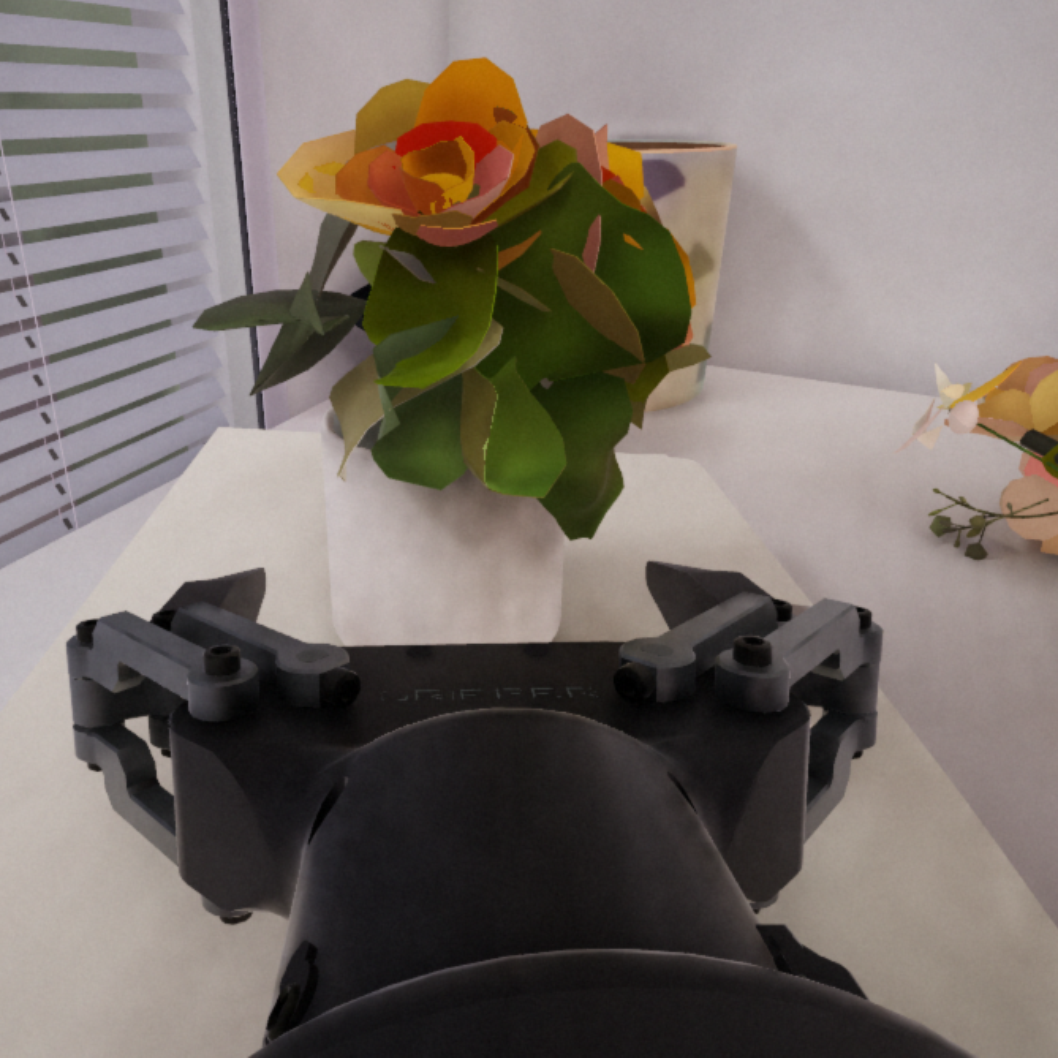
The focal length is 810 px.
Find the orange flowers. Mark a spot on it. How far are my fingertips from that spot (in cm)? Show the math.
Where the fingertips would meet: at (453, 562), depth ≈ 23.5 cm
Orange flowers: at (508, 215), depth ≈ 17.7 cm
Forward = object depth − fingertip depth = 17.7 − 23.5 = -5.8 cm
Right of the fingertips ≈ 0.9 cm
Down from the fingertips ≈ -8.3 cm
Distance = √(forward² + right² + down²) = √((-5.8)² + 0.9² + (-8.3)²) = 10.2 cm
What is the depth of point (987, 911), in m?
0.157
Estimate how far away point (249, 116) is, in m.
0.534
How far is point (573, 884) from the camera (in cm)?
6.2
